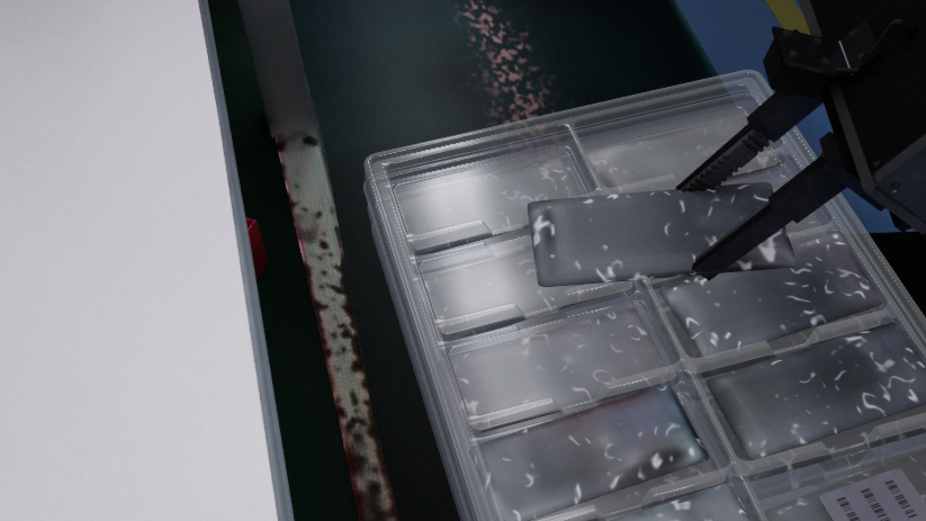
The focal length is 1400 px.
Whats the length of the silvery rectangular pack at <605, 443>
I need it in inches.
about 4.7 inches
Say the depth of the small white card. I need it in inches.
about 30.5 inches
